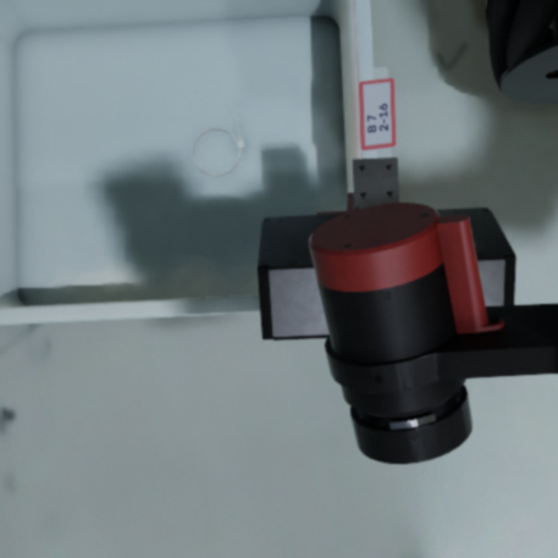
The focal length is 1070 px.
[request] What's the camera's distance to the white plastic tray at (32, 213) in inches? Roughly is fine. Digits only.
[reply] 32
[request] What's the camera's distance to pixel (114, 79) in inches? Roughly is fine. Digits only.
[reply] 33
[request] Range to pixel (353, 143) in inches? Roughly is fine. Digits only.
[reply] 30
[request] Pixel (138, 211) and pixel (423, 374): which is further from the camera?
[reply] pixel (138, 211)
